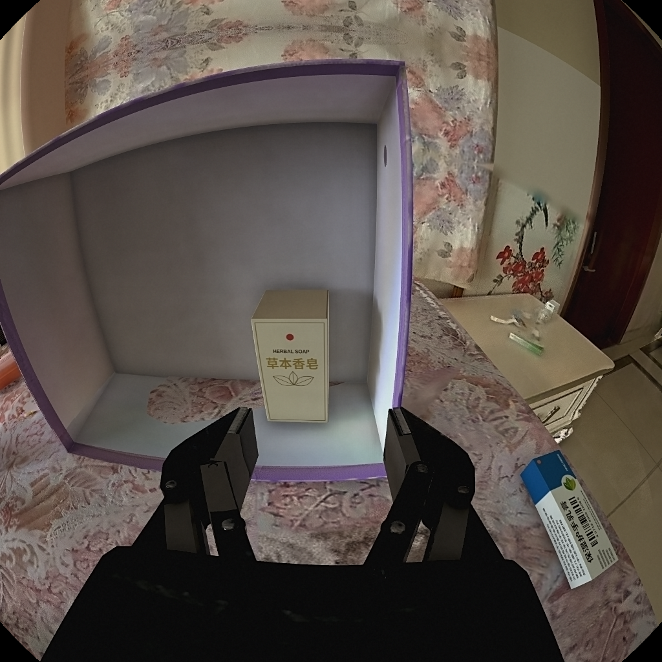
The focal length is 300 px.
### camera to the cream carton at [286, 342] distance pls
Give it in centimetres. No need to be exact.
Depth: 20 centimetres.

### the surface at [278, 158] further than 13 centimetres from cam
Yep.

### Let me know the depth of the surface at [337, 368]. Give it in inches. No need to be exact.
About 11 inches.

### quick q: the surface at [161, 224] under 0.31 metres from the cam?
Yep.

